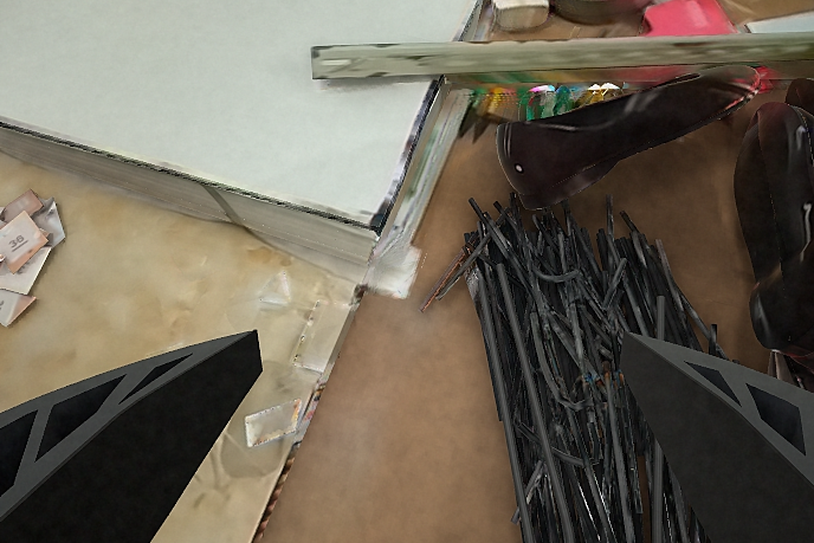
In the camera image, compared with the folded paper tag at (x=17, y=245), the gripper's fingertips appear lower.
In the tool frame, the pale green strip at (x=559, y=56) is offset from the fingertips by 90mm right, 87mm up and 318mm forward.
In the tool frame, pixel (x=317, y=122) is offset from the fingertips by 100mm left, 38mm up and 270mm forward.
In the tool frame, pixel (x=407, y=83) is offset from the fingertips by 34mm left, 66mm up and 295mm forward.
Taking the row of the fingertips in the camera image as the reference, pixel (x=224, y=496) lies below it.
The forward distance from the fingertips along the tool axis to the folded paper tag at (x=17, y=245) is 260mm.
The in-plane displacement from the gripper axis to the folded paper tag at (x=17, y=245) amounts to 348mm left and 58mm down.
